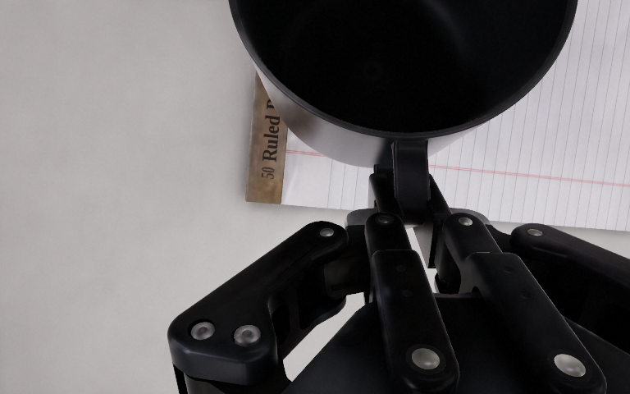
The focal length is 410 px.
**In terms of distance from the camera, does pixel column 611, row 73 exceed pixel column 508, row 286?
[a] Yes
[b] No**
a

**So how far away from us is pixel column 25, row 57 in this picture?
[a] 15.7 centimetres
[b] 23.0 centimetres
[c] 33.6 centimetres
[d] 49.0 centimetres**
b

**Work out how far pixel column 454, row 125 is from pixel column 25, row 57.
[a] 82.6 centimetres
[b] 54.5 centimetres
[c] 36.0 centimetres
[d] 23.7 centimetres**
d

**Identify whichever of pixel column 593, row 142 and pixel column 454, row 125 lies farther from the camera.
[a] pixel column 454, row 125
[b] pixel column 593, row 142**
b

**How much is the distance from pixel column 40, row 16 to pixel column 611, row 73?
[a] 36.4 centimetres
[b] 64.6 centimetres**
a

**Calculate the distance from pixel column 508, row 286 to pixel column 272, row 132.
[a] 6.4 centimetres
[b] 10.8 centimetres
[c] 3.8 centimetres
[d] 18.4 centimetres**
d

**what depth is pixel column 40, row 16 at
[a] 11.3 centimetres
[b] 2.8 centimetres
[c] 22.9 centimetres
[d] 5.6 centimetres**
c

